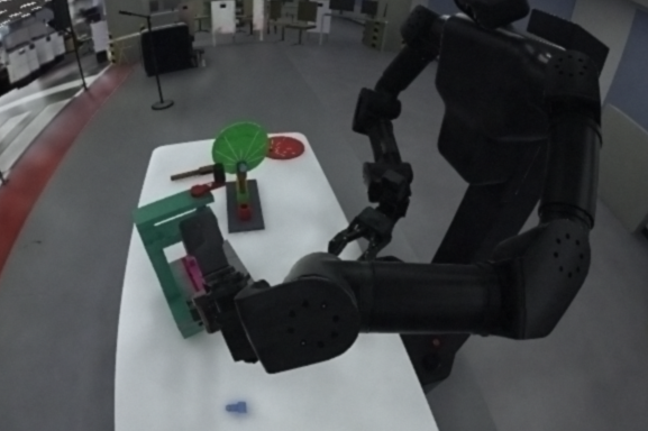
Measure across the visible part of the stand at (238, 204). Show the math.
True size ~ 9.6 cm
Opposite edges: (226, 206), (260, 202)
Size in the image = sqrt((260 - 226)**2 + (206 - 202)**2) = 34 px
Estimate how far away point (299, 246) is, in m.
0.796
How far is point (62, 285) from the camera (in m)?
1.515
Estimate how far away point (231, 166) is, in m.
0.774
